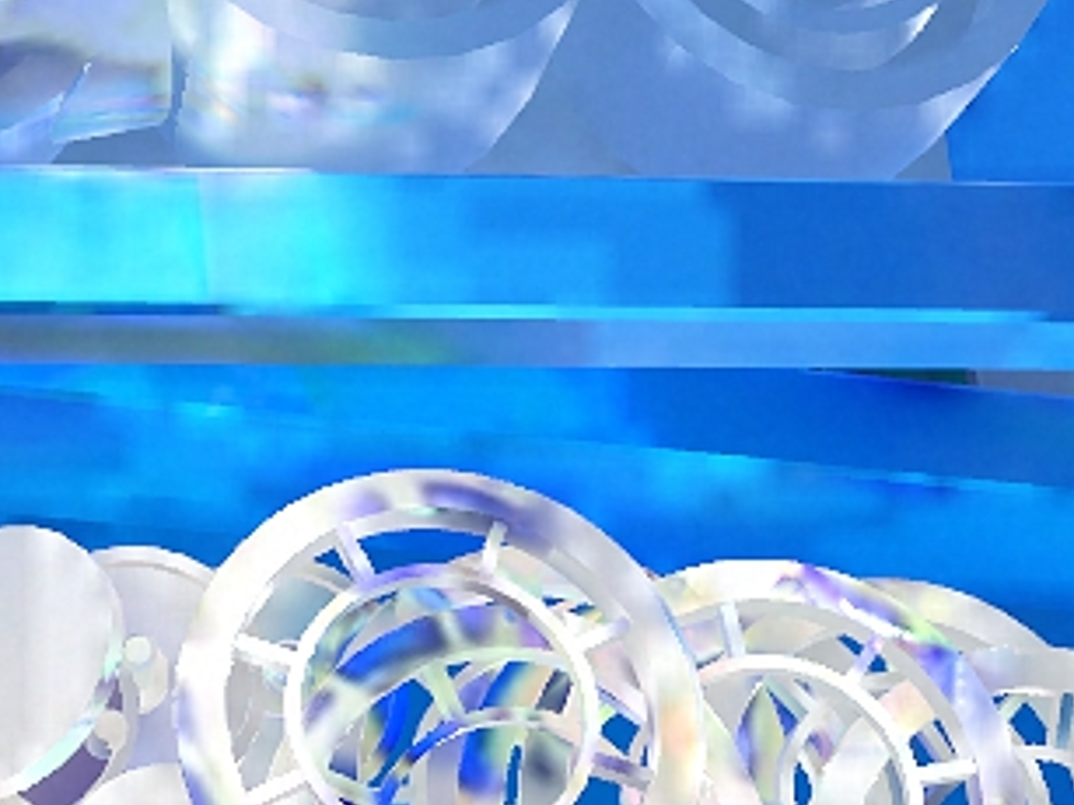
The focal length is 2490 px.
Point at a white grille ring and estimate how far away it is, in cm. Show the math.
Pixel: (204, 719)
Opposite edges: (174, 724), (705, 724)
Span in pixels = 705 - 174 = 531 px
Physical span ≈ 5.9 cm
Distance = focal length * physical span / span in pixels = 2490 * 5.9 / 531 = 27.7 cm
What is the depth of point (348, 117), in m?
0.28
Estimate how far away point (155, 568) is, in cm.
30.3
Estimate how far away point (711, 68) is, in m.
0.27
